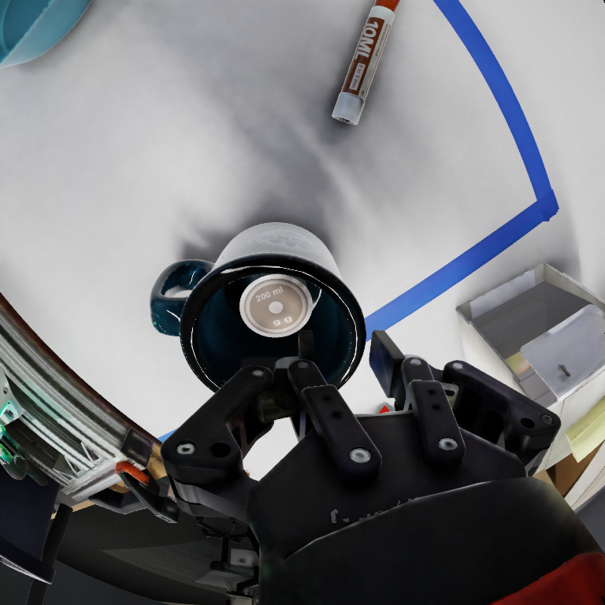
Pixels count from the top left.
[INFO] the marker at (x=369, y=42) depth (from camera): 0.152 metres
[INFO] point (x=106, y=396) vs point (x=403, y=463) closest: point (x=403, y=463)
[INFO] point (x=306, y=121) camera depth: 0.193 metres
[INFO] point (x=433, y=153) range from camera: 0.205 metres
